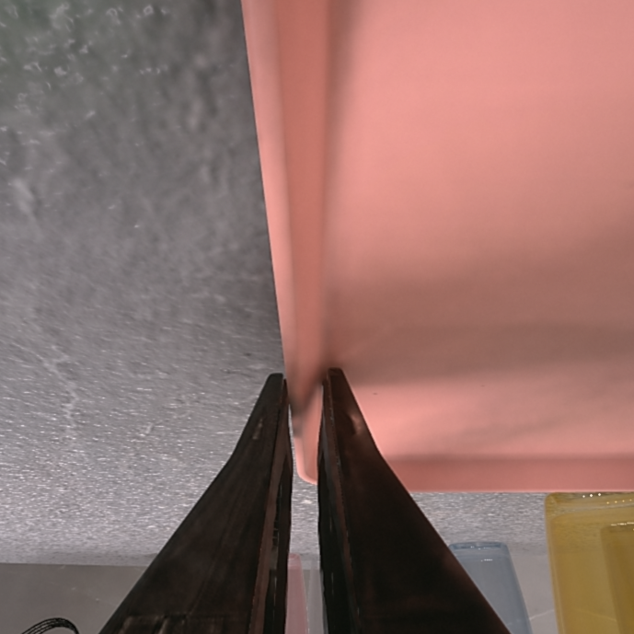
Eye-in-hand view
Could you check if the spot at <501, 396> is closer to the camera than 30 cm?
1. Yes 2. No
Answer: 1.
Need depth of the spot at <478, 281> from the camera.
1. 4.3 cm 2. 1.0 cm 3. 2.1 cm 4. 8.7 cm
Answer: 4.
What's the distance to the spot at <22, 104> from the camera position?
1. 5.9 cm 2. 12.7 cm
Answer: 1.
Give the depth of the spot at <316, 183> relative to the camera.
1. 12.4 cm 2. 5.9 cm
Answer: 2.
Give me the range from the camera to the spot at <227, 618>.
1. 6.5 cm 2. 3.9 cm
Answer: 1.
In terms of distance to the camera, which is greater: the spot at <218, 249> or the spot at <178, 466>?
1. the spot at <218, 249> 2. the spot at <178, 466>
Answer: 2.
